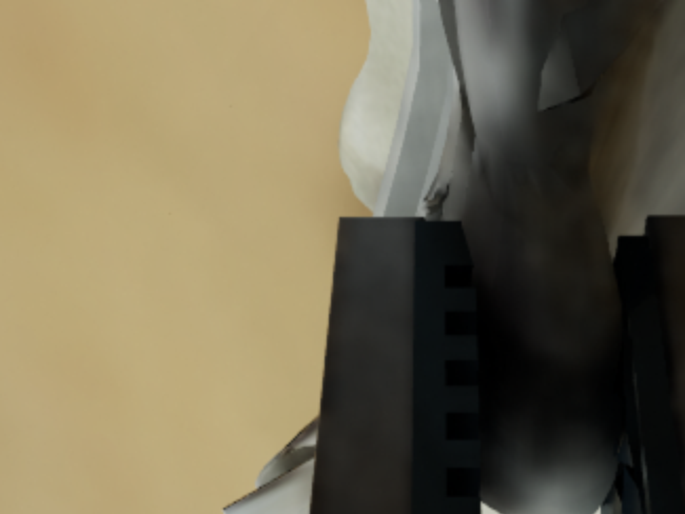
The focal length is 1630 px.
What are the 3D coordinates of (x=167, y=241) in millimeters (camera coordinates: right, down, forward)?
(-56, -5, 531)

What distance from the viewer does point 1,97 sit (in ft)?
1.734

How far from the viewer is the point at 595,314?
0.103 metres

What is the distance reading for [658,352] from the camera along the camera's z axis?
4.03 inches

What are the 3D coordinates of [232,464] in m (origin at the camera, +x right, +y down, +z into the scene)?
(-0.039, 0.075, 0.599)

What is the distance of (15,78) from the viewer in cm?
51.8

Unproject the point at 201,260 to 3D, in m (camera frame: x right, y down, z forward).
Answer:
(-0.045, 0.001, 0.528)

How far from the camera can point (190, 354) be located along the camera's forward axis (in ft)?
1.862

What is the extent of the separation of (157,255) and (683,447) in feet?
1.478

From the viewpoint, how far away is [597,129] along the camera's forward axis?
0.106 m

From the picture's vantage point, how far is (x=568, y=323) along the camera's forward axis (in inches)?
4.04

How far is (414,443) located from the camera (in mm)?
97

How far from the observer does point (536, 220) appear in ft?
0.338
